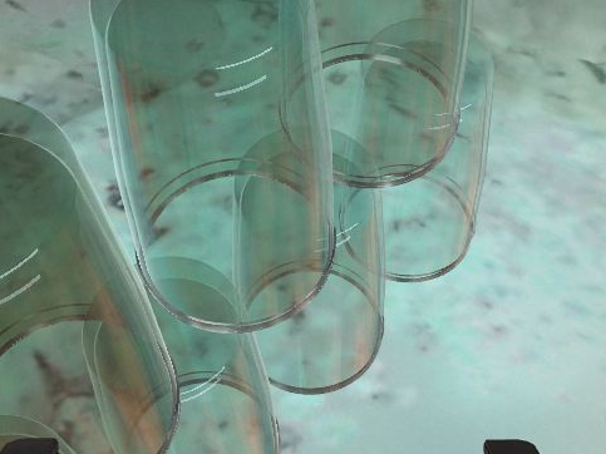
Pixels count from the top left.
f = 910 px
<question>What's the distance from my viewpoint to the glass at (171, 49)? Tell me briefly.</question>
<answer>The glass at (171, 49) has a depth from the camera of 0.199 m.</answer>
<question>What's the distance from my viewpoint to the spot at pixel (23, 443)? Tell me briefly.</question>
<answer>The spot at pixel (23, 443) has a depth from the camera of 0.145 m.</answer>
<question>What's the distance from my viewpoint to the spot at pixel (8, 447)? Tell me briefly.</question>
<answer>The spot at pixel (8, 447) has a depth from the camera of 0.144 m.</answer>
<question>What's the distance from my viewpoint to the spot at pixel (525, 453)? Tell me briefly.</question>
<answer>The spot at pixel (525, 453) has a depth from the camera of 0.141 m.</answer>
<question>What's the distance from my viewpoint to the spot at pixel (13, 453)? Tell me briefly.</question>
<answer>The spot at pixel (13, 453) has a depth from the camera of 0.142 m.</answer>
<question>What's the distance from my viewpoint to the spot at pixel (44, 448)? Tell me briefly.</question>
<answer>The spot at pixel (44, 448) has a depth from the camera of 0.143 m.</answer>
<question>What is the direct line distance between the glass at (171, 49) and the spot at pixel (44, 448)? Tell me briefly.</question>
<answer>The Euclidean distance from the glass at (171, 49) to the spot at pixel (44, 448) measures 0.093 m.</answer>
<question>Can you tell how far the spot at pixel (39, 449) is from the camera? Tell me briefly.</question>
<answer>From the lens, the spot at pixel (39, 449) is about 0.143 m away.</answer>
